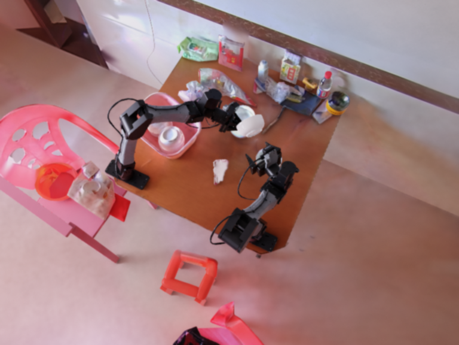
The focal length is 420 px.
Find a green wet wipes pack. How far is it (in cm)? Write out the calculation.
Position in the image: (193, 53)
Edge pixels: (178, 44), (218, 54)
Size in pixels = sqrt((218 - 178)^2 + (54 - 44)^2) = 41 px
Actual size: about 21.1 cm
Depth = focal length * actual size / size in pixels = 420 * 21.1 / 41 = 216.1 cm
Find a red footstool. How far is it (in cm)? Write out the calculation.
Position in the image: (204, 288)
Edge pixels: (167, 268), (213, 283)
Size in pixels = sqrt((213 - 167)^2 + (283 - 268)^2) = 48 px
Actual size: about 26.2 cm
Depth = focal length * actual size / size in pixels = 420 * 26.2 / 48 = 229.2 cm
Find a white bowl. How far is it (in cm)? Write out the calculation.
Position in the image: (248, 129)
Edge pixels: (239, 132), (263, 120)
Size in pixels = sqrt((263 - 239)^2 + (132 - 120)^2) = 27 px
Actual size: about 10.9 cm
Depth = focal length * actual size / size in pixels = 420 * 10.9 / 27 = 169.6 cm
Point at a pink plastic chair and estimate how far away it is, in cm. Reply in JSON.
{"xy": [13, 173], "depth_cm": 198.5}
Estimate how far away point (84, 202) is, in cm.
205.2
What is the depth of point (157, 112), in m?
1.524
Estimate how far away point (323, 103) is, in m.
1.958
